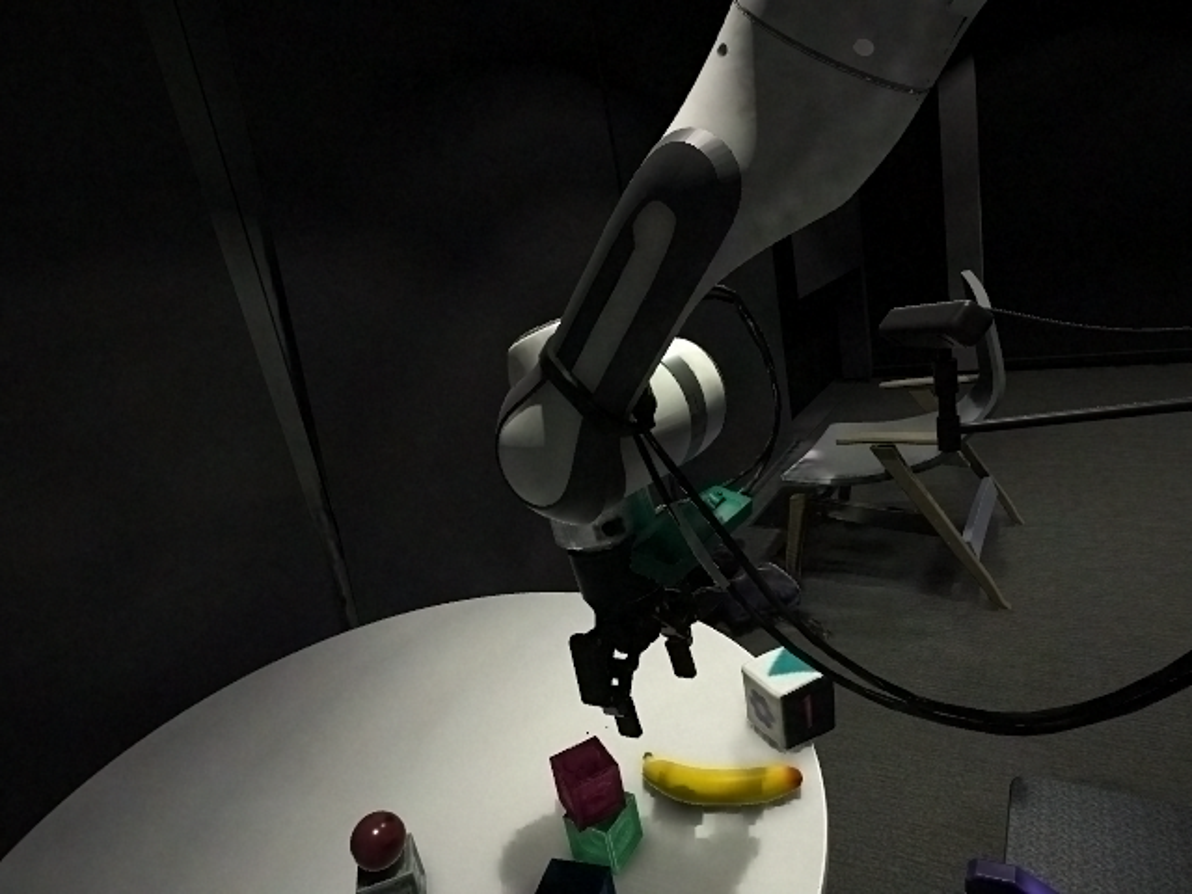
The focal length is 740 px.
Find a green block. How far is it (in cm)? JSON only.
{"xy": [619, 840], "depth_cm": 72.8}
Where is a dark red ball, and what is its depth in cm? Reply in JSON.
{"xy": [380, 833], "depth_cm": 69.7}
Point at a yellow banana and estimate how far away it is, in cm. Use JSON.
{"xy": [742, 786], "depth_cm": 76.5}
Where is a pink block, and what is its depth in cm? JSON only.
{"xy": [578, 790], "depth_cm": 70.5}
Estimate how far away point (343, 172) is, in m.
1.546
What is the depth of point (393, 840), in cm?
70.0
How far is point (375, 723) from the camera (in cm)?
104.4
